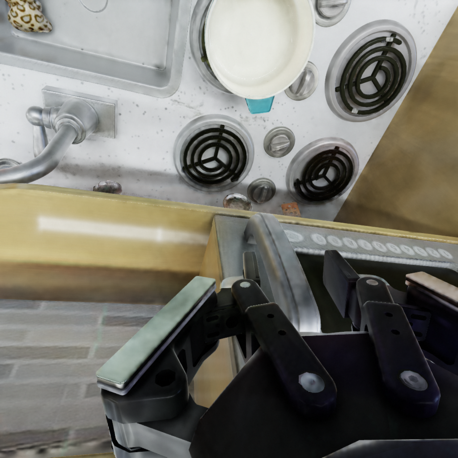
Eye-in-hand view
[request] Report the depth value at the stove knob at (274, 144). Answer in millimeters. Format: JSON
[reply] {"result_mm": 469}
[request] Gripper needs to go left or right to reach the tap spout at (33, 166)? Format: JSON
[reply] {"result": "left"}
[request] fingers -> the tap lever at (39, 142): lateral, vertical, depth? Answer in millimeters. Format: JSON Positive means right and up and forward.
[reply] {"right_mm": -290, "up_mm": 61, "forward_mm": 231}
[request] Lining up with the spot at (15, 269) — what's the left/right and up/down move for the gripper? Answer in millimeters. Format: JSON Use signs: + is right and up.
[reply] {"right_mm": -232, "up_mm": -45}
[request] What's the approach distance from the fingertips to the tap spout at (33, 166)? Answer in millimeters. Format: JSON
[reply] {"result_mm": 119}
